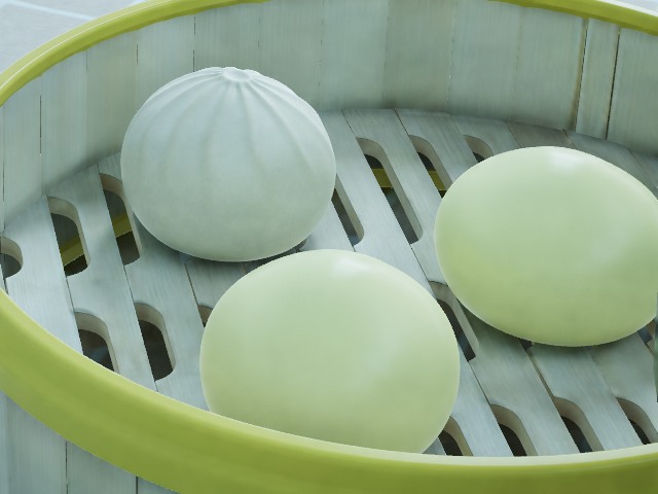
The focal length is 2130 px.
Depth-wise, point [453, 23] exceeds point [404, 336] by 14.2 cm.
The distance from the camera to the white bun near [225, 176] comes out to 48.4 cm.
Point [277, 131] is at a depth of 49.0 cm.
